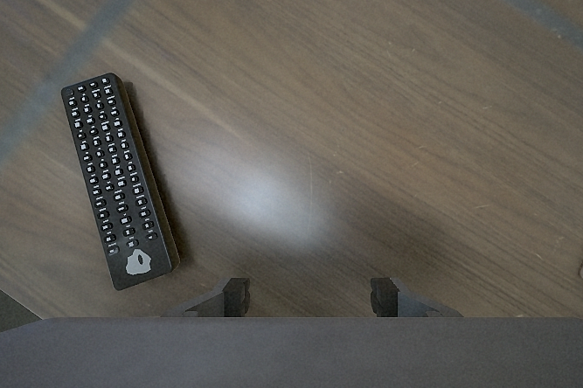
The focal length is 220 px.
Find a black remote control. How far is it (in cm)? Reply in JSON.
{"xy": [116, 176], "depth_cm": 16.5}
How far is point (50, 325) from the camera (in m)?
0.07
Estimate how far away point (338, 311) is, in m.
0.18
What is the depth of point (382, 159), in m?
0.19
